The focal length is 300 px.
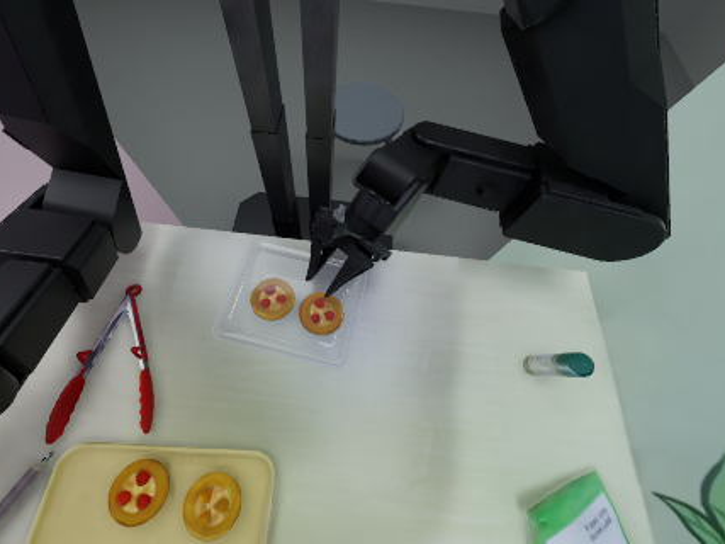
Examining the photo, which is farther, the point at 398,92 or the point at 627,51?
the point at 398,92

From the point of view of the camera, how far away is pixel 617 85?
275mm

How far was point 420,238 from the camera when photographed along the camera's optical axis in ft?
4.887

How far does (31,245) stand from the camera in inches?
12.48

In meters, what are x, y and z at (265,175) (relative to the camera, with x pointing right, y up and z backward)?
(-0.199, 0.194, -0.599)

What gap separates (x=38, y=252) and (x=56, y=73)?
191 mm

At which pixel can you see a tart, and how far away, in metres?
[136, 498], 0.365 metres

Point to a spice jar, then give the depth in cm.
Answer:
(544, 364), 49.1 cm

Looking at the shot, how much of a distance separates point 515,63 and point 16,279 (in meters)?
0.540

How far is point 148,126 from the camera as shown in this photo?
1.564m

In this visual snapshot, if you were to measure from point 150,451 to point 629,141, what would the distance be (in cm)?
67.3

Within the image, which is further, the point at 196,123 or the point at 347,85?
the point at 196,123

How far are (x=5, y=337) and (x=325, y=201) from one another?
52.7cm

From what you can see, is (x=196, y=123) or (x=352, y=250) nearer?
(x=352, y=250)

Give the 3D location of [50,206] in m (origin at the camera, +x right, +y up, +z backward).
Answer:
(-0.417, 0.087, -0.368)

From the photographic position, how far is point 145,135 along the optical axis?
5.046 feet

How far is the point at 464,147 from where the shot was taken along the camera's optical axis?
14.84 inches

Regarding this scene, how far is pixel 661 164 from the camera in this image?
0.328 meters

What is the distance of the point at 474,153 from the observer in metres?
0.376
